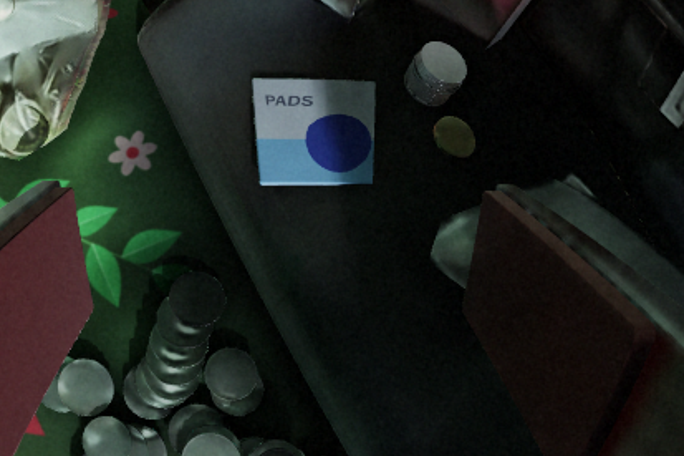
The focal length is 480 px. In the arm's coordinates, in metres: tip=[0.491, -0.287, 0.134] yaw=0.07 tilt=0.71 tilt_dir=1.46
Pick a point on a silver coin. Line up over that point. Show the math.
Silver coin: at (105, 431)
Spot straight below the gripper: (231, 326)
Offset right in the image ≈ -0.054 m
Offset up in the image ≈ -0.048 m
Image right, in the arm's axes = (cos(yaw), sin(yaw)) = (cos(0.07), sin(0.07)) = (0.998, 0.070)
Image up, in the arm's axes = (-sin(yaw), cos(yaw)) = (-0.070, 0.998)
Move = offset right × image right + offset up × image up = -0.054 × (0.998, 0.070) + (-0.048) × (-0.070, 0.998) = (-0.051, -0.052) m
Target = tip + move = (0.491, -0.287) + (-0.051, -0.052) = (0.440, -0.339) m
Distance to move = √((-0.051)² + (-0.052)²) = 0.073 m
Lined up to begin with (within 0.02 m)? 0.073 ≥ 0.02, so no
